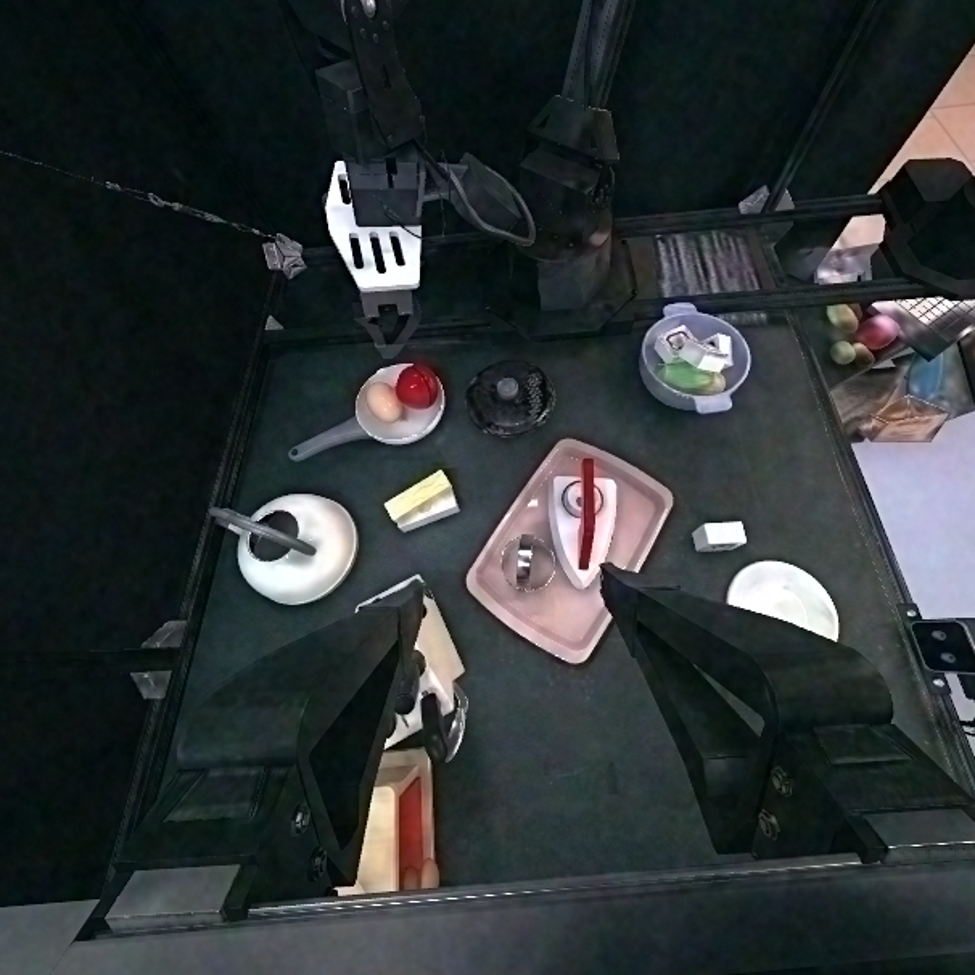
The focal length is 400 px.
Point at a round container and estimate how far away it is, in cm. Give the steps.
Position in the image: (679, 311)
Endpoints: (645, 337), (739, 384)
Span in pixels = sqrt((739 - 645)^2 + (384 - 337)^2) = 105 px
Real span ≈ 11.9 cm
Distance = focal length * real span / span in pixels = 400 * 11.9 / 105 = 45.3 cm
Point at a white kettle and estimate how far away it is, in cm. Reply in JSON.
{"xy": [311, 547], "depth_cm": 38.4}
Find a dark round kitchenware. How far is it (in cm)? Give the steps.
Position in the image: (509, 383)
Endpoints: (464, 399), (554, 399)
Span in pixels = 554 - 464 = 90 px
Real span ≈ 11.5 cm
Distance = focal length * real span / span in pixels = 400 * 11.5 / 90 = 51.1 cm
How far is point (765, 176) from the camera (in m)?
0.581
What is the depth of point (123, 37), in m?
0.405
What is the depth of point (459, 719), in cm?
31.4
